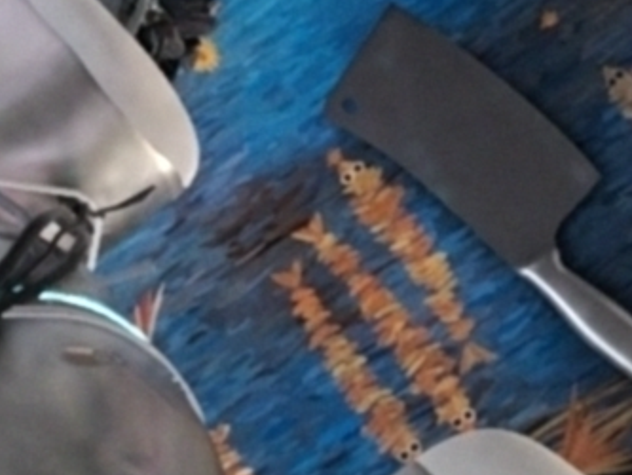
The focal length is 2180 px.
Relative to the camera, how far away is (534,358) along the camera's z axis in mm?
1297

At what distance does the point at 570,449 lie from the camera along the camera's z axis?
1.28 metres

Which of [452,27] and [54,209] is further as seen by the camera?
[452,27]

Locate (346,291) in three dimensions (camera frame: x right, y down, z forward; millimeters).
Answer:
(18, 33, 1315)

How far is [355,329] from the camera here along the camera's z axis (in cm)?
131.0

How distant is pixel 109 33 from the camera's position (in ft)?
2.58

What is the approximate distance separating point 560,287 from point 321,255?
146 mm

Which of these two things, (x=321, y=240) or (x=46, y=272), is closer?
(x=46, y=272)

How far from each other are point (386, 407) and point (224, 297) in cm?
11.9

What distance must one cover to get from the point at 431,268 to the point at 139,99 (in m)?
0.55

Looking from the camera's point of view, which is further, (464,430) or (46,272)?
(464,430)

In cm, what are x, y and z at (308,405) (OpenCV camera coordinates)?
(-0.4, 10.0, 130.2)

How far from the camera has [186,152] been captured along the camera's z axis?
806 millimetres

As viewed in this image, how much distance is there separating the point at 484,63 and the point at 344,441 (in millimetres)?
248

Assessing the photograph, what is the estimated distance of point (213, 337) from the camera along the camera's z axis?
51.81 inches

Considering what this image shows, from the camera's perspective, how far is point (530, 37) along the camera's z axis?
1.34 meters

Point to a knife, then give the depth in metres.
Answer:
(490,130), 1.323 metres

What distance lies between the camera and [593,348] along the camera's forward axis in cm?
129.5
